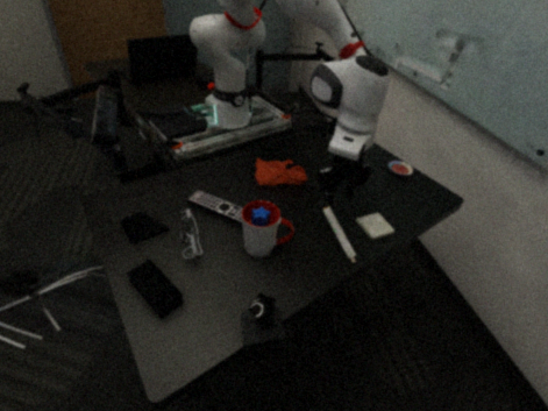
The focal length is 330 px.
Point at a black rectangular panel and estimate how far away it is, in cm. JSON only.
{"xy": [156, 68], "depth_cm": 165.2}
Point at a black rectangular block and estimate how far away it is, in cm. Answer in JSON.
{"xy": [152, 289], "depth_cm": 66.8}
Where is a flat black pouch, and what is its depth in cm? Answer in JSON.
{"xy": [146, 226], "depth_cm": 82.3}
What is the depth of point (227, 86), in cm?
116.6
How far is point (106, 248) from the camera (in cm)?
77.3
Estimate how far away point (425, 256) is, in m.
1.868
